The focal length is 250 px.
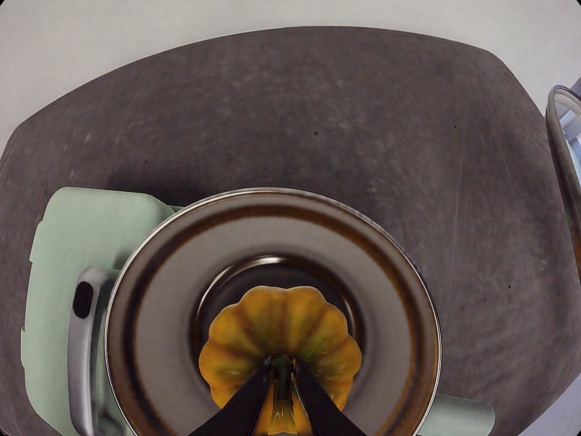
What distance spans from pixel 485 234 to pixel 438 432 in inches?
9.93

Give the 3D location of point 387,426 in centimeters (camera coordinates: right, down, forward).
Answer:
(4.9, 10.4, 8.6)

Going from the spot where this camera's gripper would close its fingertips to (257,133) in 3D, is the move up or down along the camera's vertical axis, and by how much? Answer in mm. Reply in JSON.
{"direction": "up", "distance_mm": 168}

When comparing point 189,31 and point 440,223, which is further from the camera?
point 189,31

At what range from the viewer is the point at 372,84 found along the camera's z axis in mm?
326

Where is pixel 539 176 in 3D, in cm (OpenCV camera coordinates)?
(44.7, -7.4, 27.9)

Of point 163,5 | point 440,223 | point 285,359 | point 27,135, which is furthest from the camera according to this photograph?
point 27,135

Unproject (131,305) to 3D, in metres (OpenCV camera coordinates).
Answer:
(-0.082, 0.045, 0.105)

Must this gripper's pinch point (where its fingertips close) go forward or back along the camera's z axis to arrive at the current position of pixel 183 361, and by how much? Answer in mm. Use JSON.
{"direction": "forward", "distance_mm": 61}

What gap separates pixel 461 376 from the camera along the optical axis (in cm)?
19.3

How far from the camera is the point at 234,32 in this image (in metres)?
0.382

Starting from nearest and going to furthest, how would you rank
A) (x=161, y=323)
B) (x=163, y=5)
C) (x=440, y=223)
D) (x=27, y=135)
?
(x=161, y=323)
(x=440, y=223)
(x=163, y=5)
(x=27, y=135)

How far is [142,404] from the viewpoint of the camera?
8.7cm

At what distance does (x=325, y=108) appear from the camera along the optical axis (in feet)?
1.005

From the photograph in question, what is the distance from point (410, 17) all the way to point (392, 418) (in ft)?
2.075

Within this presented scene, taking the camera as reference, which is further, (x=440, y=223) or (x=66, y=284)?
(x=440, y=223)

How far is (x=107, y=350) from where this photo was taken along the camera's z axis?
3.29 inches

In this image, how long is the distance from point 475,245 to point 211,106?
0.391 m

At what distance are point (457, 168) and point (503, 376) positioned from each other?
286 mm

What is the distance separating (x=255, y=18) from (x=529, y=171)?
0.568m

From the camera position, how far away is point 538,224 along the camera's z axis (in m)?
0.250

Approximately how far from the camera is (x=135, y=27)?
0.303 m

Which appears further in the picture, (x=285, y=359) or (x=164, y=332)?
(x=164, y=332)

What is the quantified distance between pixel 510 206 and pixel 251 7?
0.542m

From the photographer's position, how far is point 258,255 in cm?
18.8

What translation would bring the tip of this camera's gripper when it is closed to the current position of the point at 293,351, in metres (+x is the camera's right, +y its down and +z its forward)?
(0.004, -0.005, 0.009)

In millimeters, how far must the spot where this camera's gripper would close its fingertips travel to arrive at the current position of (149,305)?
83
